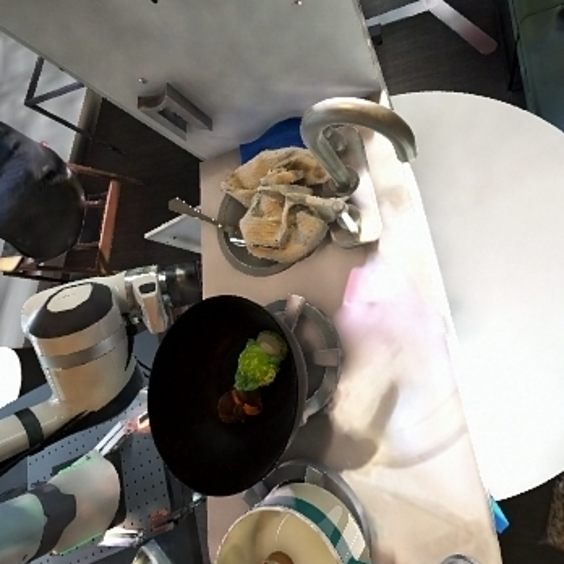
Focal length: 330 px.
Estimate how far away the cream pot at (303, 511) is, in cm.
27.6
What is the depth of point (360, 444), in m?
0.331
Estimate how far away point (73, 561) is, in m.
0.760
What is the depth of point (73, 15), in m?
0.287
